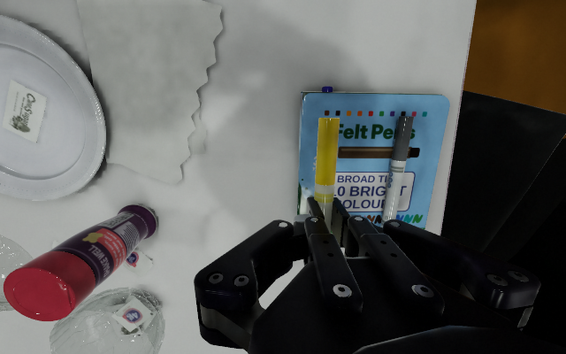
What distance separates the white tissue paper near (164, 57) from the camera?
Depth: 0.221 m.

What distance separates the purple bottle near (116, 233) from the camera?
About 0.211 m from the camera.

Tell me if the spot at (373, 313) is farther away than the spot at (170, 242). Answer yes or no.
no

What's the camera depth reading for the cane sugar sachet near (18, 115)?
Somewhere near 0.232 m.

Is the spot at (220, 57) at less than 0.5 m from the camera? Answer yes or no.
yes

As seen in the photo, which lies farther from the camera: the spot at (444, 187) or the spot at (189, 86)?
The spot at (444, 187) sits farther back.

